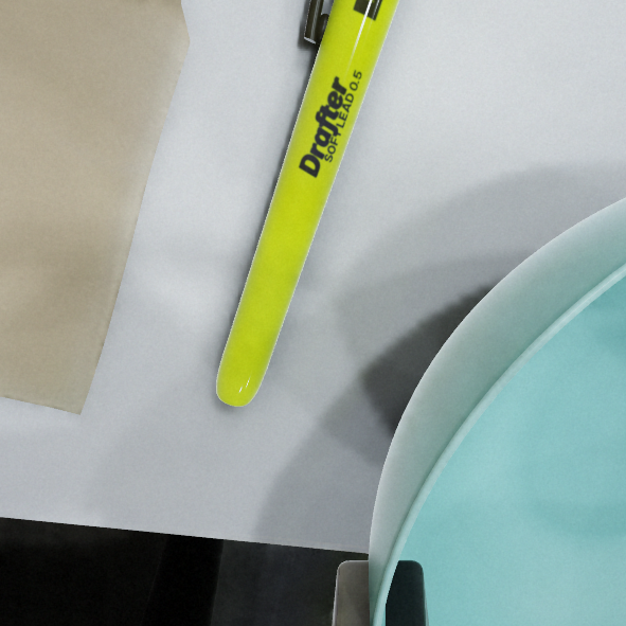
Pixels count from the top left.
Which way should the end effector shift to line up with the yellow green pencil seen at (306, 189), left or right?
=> left
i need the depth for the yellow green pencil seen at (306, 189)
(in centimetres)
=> 12.6
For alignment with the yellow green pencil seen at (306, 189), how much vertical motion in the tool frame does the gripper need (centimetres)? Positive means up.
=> 7.5
